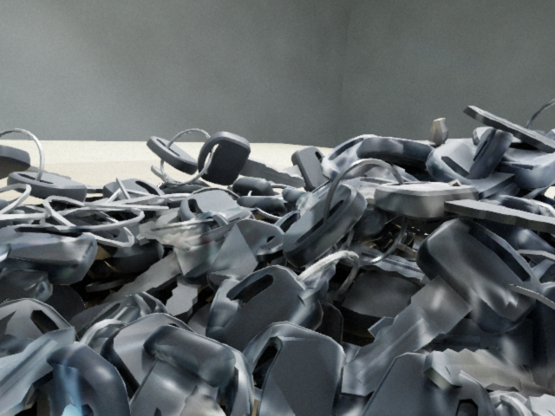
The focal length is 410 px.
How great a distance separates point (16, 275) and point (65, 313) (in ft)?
0.092

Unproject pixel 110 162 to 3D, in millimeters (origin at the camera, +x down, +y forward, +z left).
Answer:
(-64, 584, 237)

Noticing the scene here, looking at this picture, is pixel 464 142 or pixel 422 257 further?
pixel 464 142

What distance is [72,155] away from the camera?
63.8cm

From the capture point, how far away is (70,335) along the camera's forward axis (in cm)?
7.3

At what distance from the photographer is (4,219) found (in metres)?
0.102

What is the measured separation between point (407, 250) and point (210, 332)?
0.368ft

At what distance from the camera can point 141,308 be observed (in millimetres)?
90

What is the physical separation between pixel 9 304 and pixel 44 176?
0.081 metres

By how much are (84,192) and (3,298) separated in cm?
7.0

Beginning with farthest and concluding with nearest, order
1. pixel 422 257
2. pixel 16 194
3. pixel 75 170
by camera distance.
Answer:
pixel 75 170 → pixel 16 194 → pixel 422 257

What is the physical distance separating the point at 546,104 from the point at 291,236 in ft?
0.291

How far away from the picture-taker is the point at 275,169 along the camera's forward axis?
0.629 ft

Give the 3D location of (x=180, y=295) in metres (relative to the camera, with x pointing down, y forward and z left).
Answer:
(0.024, 0.114, 0.027)

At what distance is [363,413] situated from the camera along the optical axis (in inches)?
2.79

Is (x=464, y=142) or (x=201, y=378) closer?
(x=201, y=378)

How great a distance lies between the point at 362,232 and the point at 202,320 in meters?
0.051

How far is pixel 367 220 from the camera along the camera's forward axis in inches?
4.40

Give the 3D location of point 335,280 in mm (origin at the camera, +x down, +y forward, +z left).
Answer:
(26, 146, -20)

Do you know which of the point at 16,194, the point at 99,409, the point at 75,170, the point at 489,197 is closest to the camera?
the point at 99,409

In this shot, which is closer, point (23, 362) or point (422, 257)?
point (23, 362)

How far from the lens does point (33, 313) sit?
0.088 meters

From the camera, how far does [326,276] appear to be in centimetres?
9.4
